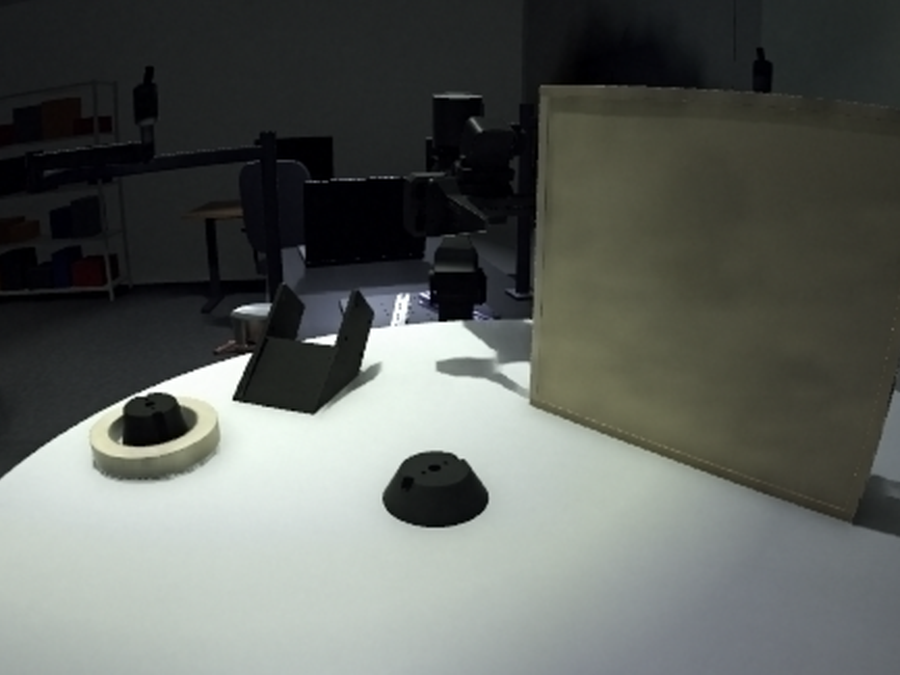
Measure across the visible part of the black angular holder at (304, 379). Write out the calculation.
Physical span ~ 10.5 cm
Edge pixels: (259, 335), (361, 362)
Span in the image = sqrt((361 - 259)**2 + (362 - 335)**2) = 106 px
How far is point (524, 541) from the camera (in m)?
0.39
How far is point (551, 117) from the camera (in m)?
0.49
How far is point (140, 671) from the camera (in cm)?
26.0
